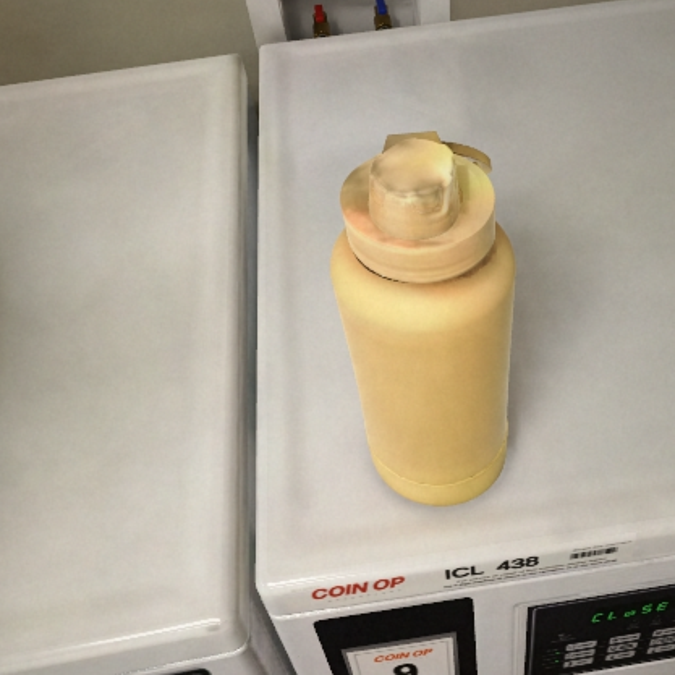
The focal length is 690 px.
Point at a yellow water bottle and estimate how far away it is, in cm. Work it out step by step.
Pixel: (444, 403)
Opposite edges: (352, 368), (509, 362)
Size in pixels = sqrt((509 - 352)**2 + (368 - 362)**2) = 157 px
Real size ~ 8.4 cm
Distance from the camera = focal length * real size / size in pixels = 690 * 8.4 / 157 = 36.9 cm
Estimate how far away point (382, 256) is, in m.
0.294
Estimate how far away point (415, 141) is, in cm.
28.9
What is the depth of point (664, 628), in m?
0.527
